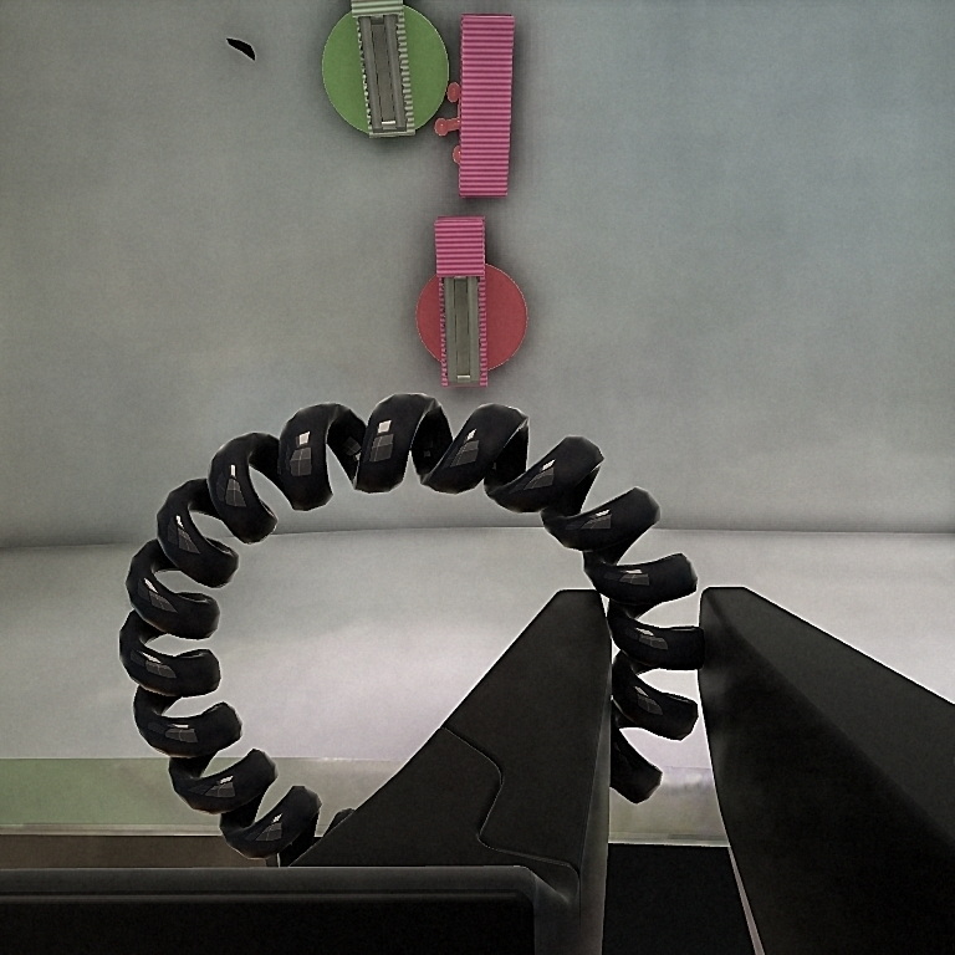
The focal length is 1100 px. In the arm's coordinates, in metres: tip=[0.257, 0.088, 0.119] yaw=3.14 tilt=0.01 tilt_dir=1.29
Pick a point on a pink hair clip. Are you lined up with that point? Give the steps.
Pink hair clip: pixel (490, 167)
Going straight down, the gripper lands at: (569, 307)
Offset right in the image: about -0.016 m
Offset up in the image: about 0.031 m
Image right, in the arm's axes = (cos(yaw), sin(yaw)) = (cos(3.14), sin(3.14)) = (-1.000, 0.002)
Image up, in the arm's axes = (-sin(yaw), cos(yaw)) = (-0.002, -1.000)
Move = offset right * image right + offset up * image up = -0.016 * (-1.000, 0.002) + 0.031 * (-0.002, -1.000) = (0.016, -0.031) m
New position = tip + move = (0.257, 0.088) + (0.016, -0.031) = (0.273, 0.057) m
Length of the move = sqrt(0.016^2 + (-0.031)^2) = 0.035 m
Lined up (within 0.02 m)? 0.035 >= 0.02, so no
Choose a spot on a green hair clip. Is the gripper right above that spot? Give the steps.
Green hair clip: pixel (387, 55)
Going straight down, the gripper lands at: (569, 307)
Offset right in the image: about -0.036 m
Offset up in the image: about 0.053 m
Image right, in the arm's axes = (cos(yaw), sin(yaw)) = (cos(3.14), sin(3.14)) = (-1.000, 0.002)
Image up, in the arm's axes = (-sin(yaw), cos(yaw)) = (-0.002, -1.000)
Move = offset right * image right + offset up * image up = -0.036 * (-1.000, 0.002) + 0.053 * (-0.002, -1.000) = (0.036, -0.053) m
New position = tip + move = (0.257, 0.088) + (0.036, -0.053) = (0.293, 0.035) m
Length of the move = sqrt(0.036^2 + (-0.053)^2) = 0.064 m
Lined up (within 0.02 m)? 0.064 >= 0.02, so no
